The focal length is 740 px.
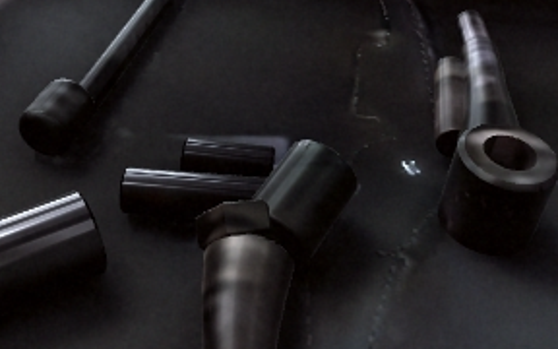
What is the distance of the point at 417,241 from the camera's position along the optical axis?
0.146m

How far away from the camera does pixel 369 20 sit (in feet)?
0.662

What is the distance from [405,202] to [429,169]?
1.2 cm

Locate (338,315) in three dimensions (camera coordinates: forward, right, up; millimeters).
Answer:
(133, 10, -24)

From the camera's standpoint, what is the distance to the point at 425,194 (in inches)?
6.10

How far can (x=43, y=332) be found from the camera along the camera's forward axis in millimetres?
127

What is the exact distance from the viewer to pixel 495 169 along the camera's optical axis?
0.440 ft

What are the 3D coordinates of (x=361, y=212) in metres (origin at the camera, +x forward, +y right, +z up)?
(0.150, 0.017, -0.007)

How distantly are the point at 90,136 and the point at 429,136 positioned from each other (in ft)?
0.250

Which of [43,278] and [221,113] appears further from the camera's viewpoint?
[221,113]

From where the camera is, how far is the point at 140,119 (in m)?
0.167

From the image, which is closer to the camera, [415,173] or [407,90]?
[415,173]

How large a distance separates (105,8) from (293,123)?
6.8 cm

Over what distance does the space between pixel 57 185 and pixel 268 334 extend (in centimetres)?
5.9

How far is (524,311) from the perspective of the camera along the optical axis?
5.35 inches

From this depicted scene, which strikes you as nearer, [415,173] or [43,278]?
[43,278]

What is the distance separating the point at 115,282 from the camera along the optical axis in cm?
13.5
